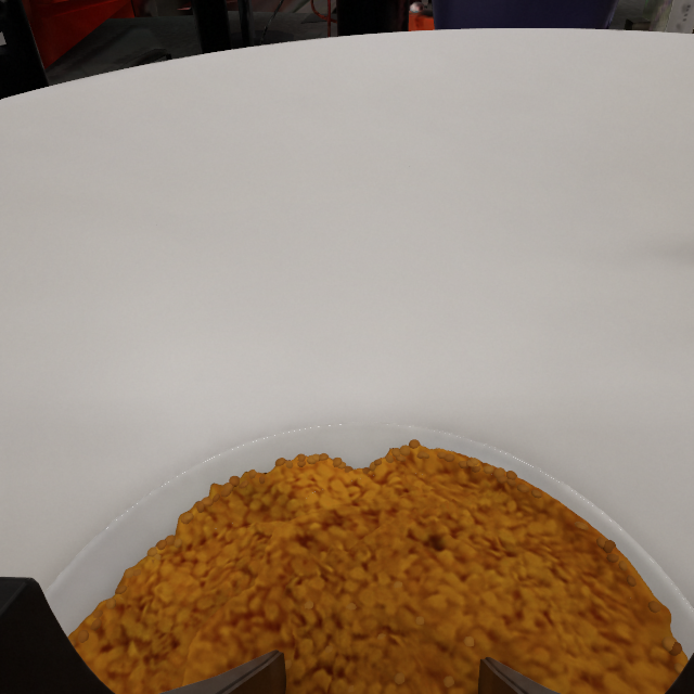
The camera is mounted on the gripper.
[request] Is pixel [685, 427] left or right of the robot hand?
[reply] right
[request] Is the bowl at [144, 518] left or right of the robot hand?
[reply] left
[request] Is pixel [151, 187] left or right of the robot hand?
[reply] left
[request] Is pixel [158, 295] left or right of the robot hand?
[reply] left
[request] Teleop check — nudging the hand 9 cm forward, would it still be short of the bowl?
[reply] nope
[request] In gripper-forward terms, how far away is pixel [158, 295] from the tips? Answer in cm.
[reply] 19.0
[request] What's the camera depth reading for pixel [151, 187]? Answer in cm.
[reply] 42.3
